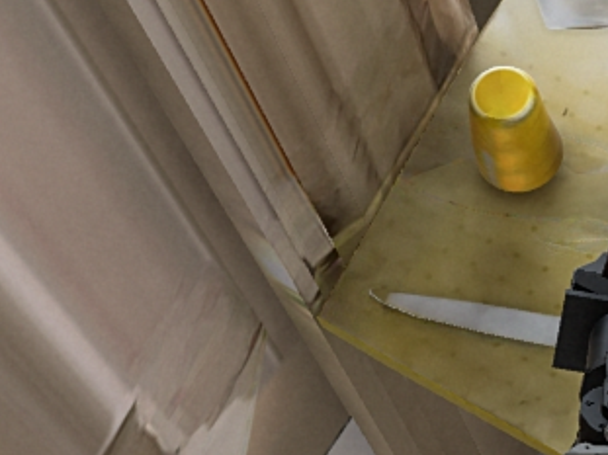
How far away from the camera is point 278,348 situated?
89.75 inches

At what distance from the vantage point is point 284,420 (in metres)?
2.370

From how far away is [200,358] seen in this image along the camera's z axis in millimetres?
2155

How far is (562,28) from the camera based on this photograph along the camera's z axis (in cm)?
223.8

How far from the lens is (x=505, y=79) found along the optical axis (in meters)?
2.094

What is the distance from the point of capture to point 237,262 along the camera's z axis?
2125 mm

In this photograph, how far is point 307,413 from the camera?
240.8 centimetres

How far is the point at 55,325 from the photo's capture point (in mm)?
1918

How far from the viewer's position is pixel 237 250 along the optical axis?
6.937 ft
